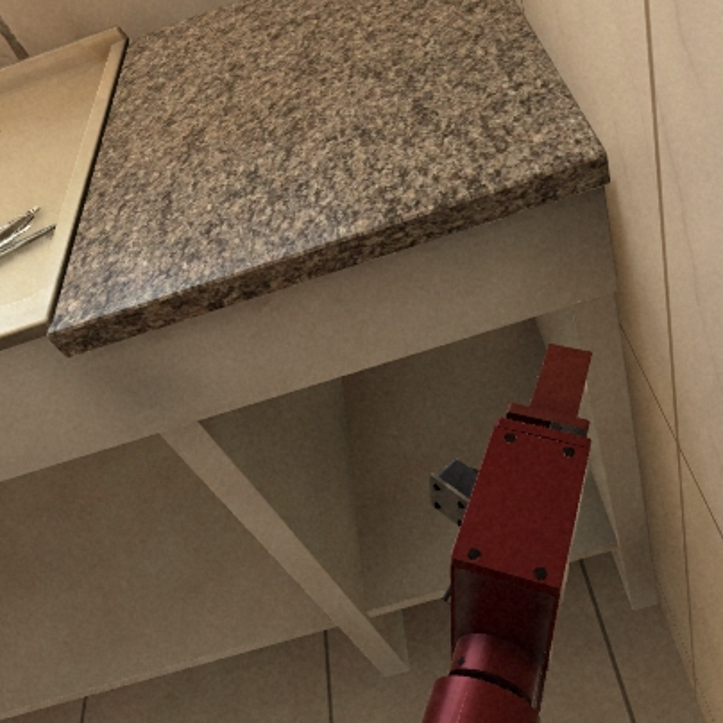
**What's the spatial distance between the surface at (201, 643) and the surface at (441, 519)?
a: 12.6 centimetres
b: 39.0 centimetres
c: 22.1 centimetres**
b

**What's the spatial distance between the surface at (509, 45) and the surface at (283, 52)?
a: 10.1 centimetres
b: 16.0 centimetres
c: 6.4 centimetres
d: 25.3 centimetres**
d

**What's the spatial distance between the surface at (185, 663) and the surface at (496, 410)?
a: 59.3 centimetres
b: 41.8 centimetres
c: 84.0 centimetres
d: 29.5 centimetres**
a

**Find the distance between the surface at (441, 519) and the camera.
a: 62.3 centimetres
b: 115.4 centimetres**
b

